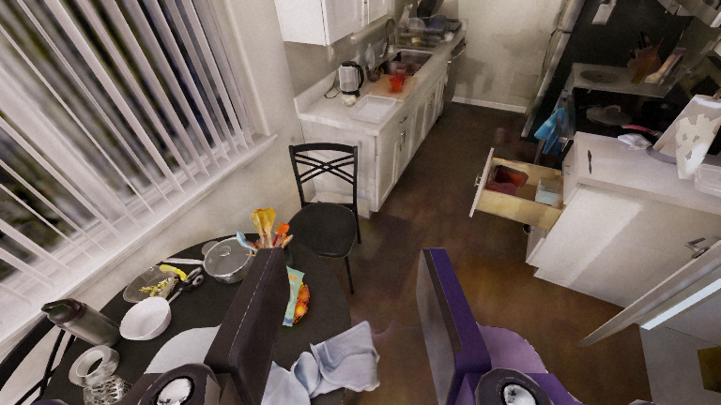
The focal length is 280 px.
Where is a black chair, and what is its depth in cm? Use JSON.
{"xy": [339, 226], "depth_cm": 177.1}
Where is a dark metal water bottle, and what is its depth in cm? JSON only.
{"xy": [60, 310], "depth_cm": 89.2}
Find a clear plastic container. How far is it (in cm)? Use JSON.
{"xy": [151, 278], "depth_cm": 124.3}
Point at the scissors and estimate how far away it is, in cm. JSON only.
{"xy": [191, 273], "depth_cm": 124.7}
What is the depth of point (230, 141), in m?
1.626
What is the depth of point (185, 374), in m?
0.049
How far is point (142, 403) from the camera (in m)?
0.045
